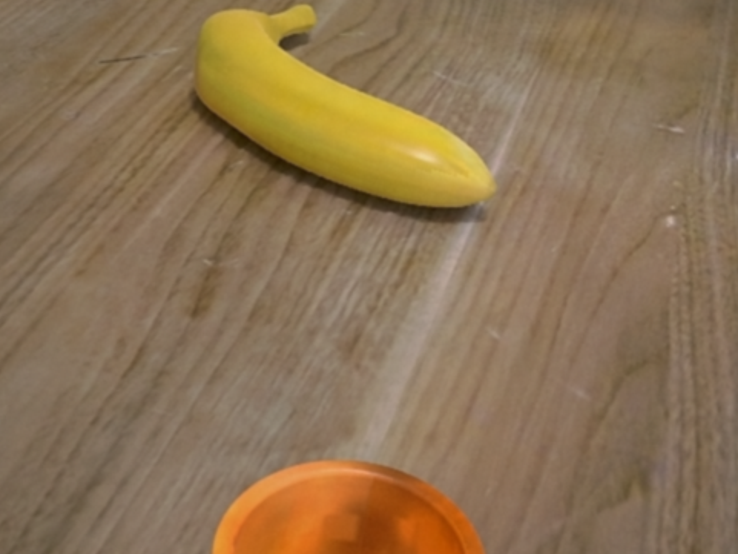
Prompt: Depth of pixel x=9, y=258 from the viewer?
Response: 39.8 cm

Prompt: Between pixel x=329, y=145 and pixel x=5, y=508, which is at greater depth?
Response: pixel x=329, y=145

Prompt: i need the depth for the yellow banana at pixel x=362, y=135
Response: 43.8 cm

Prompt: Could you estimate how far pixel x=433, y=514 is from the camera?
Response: 27.7 cm

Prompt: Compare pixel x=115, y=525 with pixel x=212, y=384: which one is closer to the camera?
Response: pixel x=115, y=525

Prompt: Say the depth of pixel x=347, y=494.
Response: 28.5 cm

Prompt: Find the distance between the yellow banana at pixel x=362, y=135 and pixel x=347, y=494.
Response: 18.4 cm

